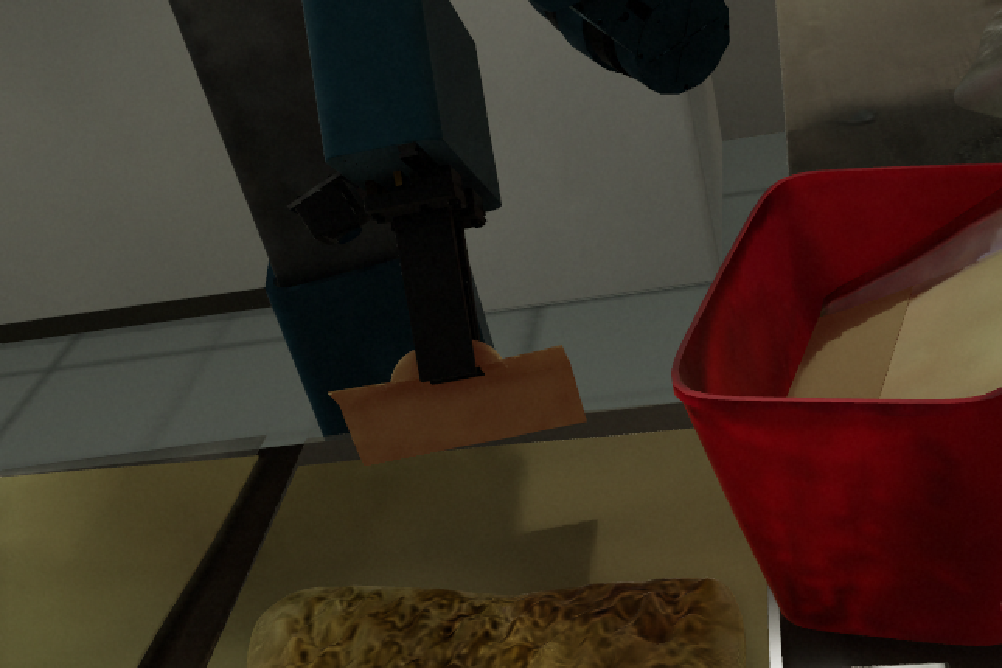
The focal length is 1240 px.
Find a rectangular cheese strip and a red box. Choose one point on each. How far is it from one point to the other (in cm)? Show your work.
Rectangular cheese strip: pixel (410, 418), depth ≈ 54.3 cm
Red box: pixel (929, 487), depth ≈ 39.5 cm
Gap in the image plane ≈ 18.7 cm
Depth gap = 54.3 - 39.5 = 14.8 cm
Distance = √(gap in the image plane² + depth gap²) = √(18.7² + 14.8²) = 23.8 cm
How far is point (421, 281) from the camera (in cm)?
51.7
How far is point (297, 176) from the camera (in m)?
0.86
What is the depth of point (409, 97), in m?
0.47
